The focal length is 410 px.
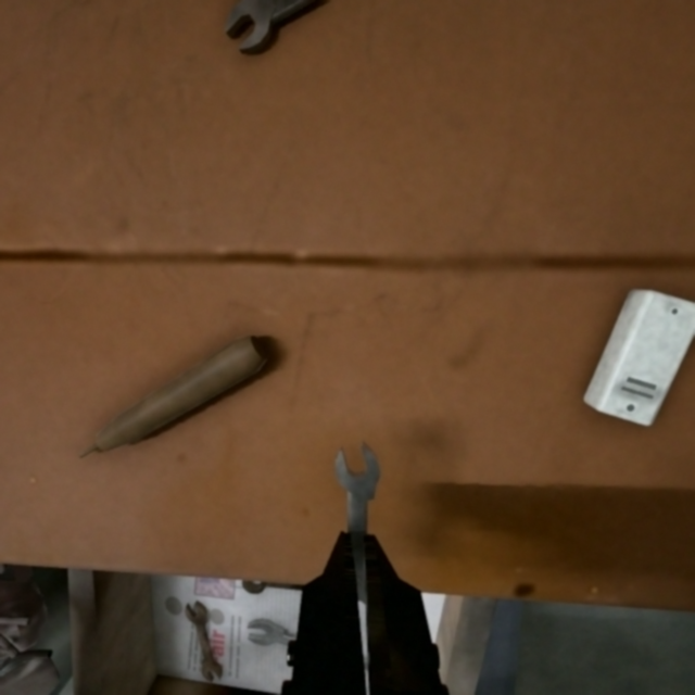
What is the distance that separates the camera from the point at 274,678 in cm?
36.7

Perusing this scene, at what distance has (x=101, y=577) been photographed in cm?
28.3

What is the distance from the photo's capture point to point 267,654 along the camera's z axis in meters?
0.362

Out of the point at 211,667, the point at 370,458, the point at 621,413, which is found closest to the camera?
the point at 370,458

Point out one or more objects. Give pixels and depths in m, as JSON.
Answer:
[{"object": "small rectangular box", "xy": [630, 382], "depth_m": 0.153}, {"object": "bright medium spanner", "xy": [279, 637], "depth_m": 0.350}, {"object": "brown spanner", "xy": [209, 659], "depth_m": 0.363}, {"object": "awl", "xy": [203, 377], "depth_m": 0.163}]

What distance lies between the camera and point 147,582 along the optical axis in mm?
346

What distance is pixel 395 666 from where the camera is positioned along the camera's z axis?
0.084 m

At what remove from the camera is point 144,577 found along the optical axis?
0.342m

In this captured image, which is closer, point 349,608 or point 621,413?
point 349,608

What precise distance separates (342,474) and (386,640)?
0.049m

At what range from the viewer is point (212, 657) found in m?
0.363

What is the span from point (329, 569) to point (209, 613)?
1.040ft

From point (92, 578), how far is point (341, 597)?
0.848 ft

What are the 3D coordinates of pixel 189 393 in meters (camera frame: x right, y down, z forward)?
(-0.063, 0.019, 0.165)

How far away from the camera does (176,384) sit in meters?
0.167

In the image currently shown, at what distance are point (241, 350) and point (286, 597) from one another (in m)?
0.279

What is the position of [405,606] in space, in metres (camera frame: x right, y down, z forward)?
(0.014, 0.063, 0.100)

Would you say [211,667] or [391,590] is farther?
[211,667]
